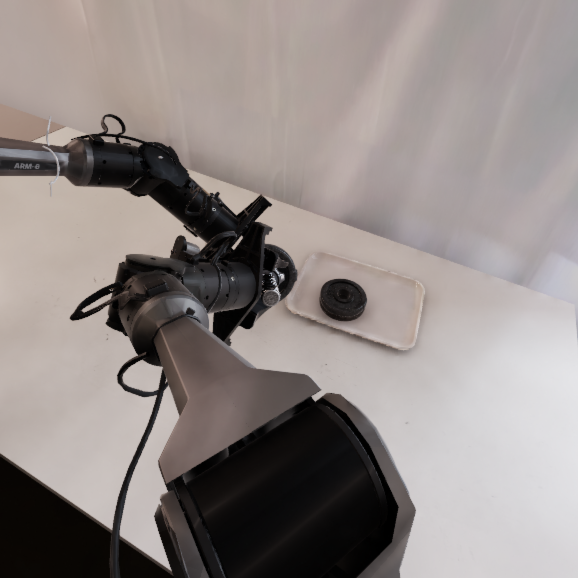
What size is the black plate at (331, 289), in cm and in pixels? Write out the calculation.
Real span: about 9.3 cm
Edge pixels: (320, 298), (367, 298)
Apparent span = 367 - 320 = 47 px
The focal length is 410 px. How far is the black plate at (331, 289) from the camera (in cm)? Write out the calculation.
Depth = focal length * real span / apparent span = 410 * 9.3 / 47 = 81.1 cm
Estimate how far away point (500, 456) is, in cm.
63.1
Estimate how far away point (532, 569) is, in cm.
52.5
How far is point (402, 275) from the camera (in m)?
0.90
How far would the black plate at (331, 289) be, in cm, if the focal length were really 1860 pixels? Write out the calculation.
Depth = focal length * real span / apparent span = 1860 * 9.3 / 47 = 368.0 cm
